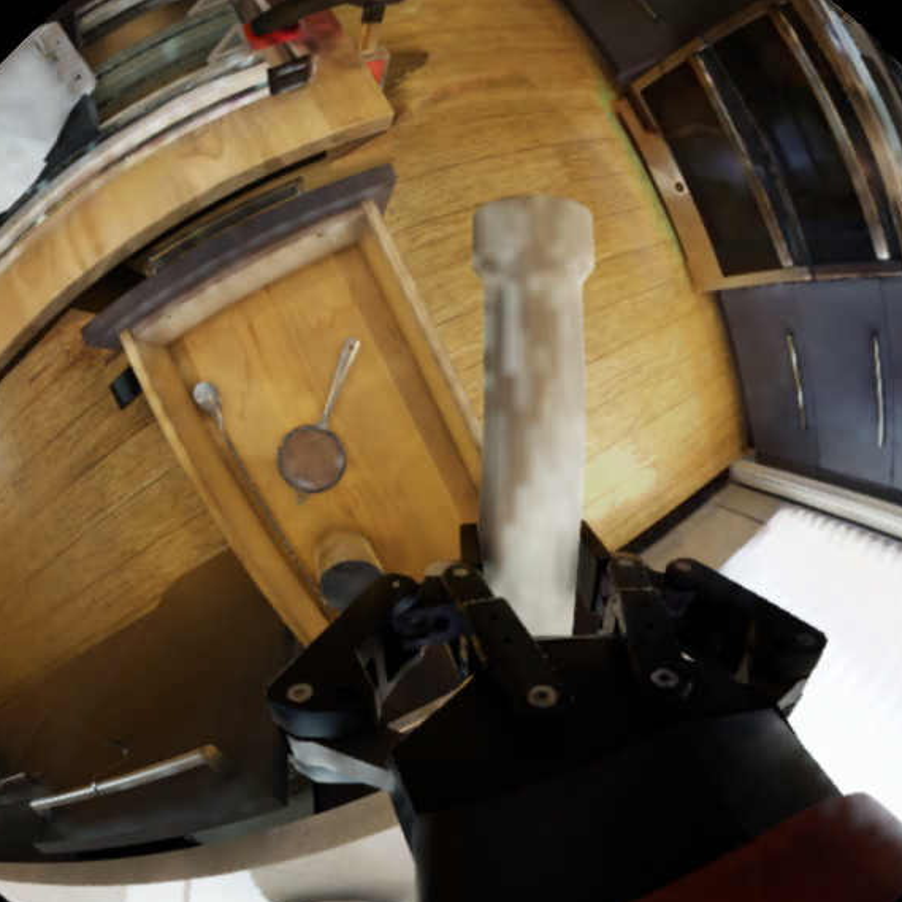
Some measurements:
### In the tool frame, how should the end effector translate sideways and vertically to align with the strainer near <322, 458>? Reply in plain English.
To center the strainer near <322, 458> on the tool axis, the gripper moves 164 millimetres left and 32 millimetres down.

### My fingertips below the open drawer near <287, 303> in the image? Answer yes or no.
Yes.

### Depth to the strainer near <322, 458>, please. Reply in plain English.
The strainer sits about 436 millimetres away.

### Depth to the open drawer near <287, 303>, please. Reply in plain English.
The open drawer near <287, 303> sits about 402 millimetres away.

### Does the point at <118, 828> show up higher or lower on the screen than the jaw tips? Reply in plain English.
The point at <118, 828> is lower in the frame.

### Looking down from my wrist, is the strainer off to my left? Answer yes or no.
Yes.

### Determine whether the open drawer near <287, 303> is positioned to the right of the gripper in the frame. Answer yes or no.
No.

